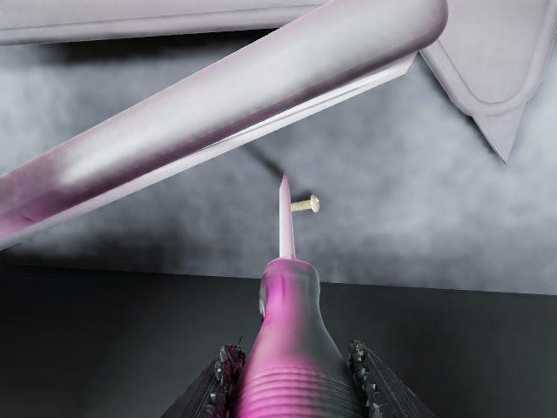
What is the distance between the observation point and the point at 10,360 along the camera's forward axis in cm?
24.5

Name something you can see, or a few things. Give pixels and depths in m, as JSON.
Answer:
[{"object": "screw", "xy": [314, 206], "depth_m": 0.262}, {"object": "screwdriver", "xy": [296, 356], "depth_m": 0.080}]

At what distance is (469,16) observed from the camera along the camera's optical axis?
20.0cm

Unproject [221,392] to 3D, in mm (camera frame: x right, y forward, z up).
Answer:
(-10, 71, -33)

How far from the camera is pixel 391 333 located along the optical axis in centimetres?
22.8

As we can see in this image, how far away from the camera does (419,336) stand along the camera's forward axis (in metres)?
0.224

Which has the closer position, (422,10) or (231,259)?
(422,10)

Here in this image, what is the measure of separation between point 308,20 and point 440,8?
3.4 cm

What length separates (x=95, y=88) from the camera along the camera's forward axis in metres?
0.283

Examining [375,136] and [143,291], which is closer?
[375,136]

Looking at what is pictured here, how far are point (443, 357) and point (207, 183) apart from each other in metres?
0.188

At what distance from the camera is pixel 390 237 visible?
26.9 centimetres

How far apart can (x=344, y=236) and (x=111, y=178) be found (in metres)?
0.177

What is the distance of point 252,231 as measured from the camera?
292 mm

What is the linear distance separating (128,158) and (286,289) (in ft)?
0.219

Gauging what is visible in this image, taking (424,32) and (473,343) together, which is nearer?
(424,32)

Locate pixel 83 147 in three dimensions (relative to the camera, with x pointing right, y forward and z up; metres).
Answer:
(-0.065, 0.133, 0.020)

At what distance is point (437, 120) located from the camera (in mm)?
237
